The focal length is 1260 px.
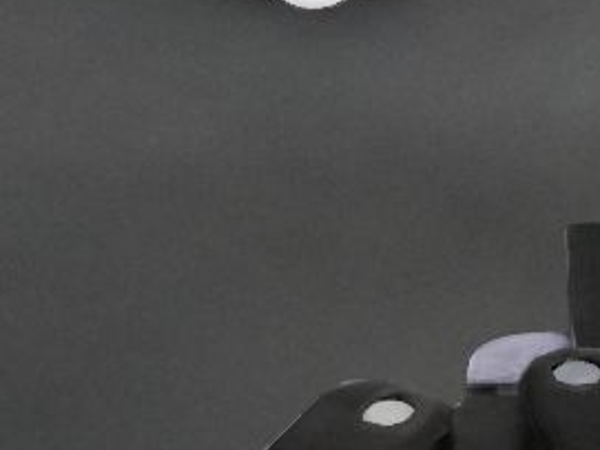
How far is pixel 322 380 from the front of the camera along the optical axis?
0.28 m

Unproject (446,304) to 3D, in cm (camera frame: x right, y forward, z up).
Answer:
(3.1, 26.9, -1.7)

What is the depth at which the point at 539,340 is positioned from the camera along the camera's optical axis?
0.14 meters

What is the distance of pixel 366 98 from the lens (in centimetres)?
25.9

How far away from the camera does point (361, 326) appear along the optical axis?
27.4cm

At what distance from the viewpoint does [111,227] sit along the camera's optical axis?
0.910 feet

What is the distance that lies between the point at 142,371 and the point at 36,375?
0.080 feet

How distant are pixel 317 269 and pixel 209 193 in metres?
0.03

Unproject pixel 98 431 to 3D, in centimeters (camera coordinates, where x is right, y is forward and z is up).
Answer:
(-4.5, 29.2, -4.6)

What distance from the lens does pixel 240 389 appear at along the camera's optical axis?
28.3 centimetres

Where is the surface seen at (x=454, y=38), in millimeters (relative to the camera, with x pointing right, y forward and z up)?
(31, 252, 38)

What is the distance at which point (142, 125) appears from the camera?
0.884 feet

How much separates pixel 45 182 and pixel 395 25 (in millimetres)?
83

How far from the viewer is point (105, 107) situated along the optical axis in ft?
0.89

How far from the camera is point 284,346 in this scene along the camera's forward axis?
10.95 inches
